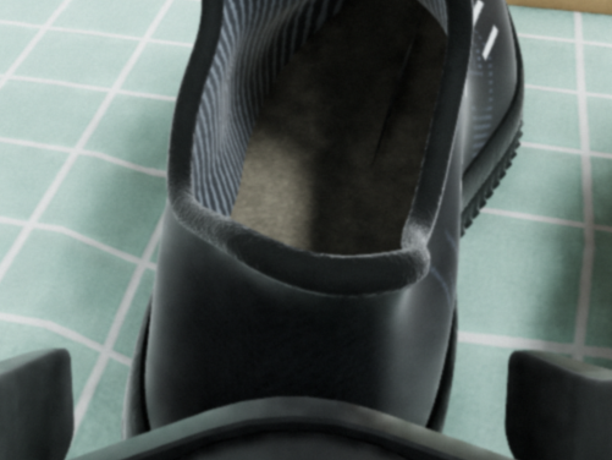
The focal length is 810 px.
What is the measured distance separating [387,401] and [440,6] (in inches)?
4.51

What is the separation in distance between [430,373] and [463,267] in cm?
9.5

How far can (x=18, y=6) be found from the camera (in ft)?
1.248

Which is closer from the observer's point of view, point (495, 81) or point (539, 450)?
point (539, 450)

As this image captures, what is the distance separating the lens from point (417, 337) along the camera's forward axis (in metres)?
0.166

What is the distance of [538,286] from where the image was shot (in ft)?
0.867

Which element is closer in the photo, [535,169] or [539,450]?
[539,450]

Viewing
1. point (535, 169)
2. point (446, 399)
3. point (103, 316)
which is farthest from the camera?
point (535, 169)

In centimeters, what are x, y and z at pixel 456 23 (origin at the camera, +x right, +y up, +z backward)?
(3.4, 4.6, -18.2)

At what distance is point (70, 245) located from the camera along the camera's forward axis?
0.275 meters

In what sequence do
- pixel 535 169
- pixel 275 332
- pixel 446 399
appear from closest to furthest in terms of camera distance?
pixel 275 332 < pixel 446 399 < pixel 535 169

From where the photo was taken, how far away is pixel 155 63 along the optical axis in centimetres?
35.1

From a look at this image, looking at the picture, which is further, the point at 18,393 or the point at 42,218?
the point at 42,218

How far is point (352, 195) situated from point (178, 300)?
0.105m

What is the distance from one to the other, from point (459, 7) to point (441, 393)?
9.0cm

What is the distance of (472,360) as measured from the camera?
244 millimetres

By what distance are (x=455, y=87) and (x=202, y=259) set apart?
0.245ft

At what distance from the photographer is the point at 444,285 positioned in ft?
0.612

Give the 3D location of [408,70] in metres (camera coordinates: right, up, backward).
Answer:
(0.040, 0.063, -0.318)

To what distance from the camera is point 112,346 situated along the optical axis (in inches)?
9.67

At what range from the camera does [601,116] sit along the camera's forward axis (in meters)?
0.327

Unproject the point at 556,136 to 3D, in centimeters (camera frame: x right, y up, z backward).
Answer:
(9.8, 3.7, -31.8)

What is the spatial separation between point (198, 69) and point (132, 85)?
153 millimetres
